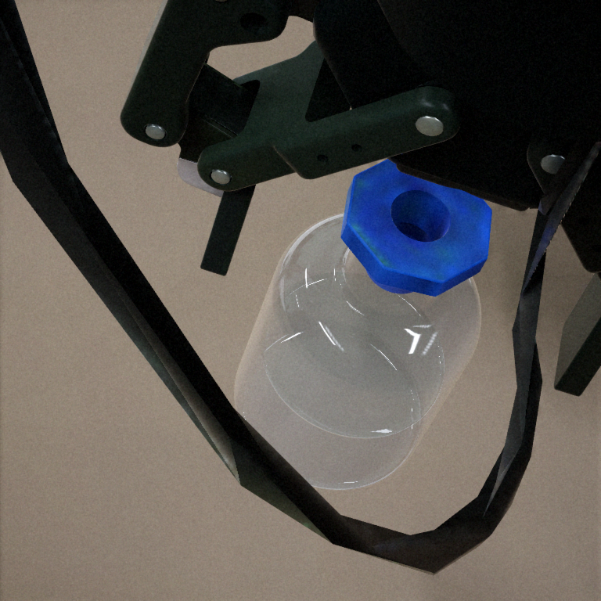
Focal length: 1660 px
Quick one: the surface at (x=552, y=330) or the surface at (x=26, y=109), which is farther out from the camera?
surface at (x=552, y=330)
Given the surface at (x=57, y=149) and the surface at (x=201, y=547), return the one closer to the camera.
surface at (x=57, y=149)
Q: distance between the surface at (x=153, y=468) and the surface at (x=26, y=109)? Measure in centimetres. Leave out the unit.
32.4
Distance of the surface at (x=159, y=343) from the lens? Measure in centimetres. Leave out the unit.
15.3
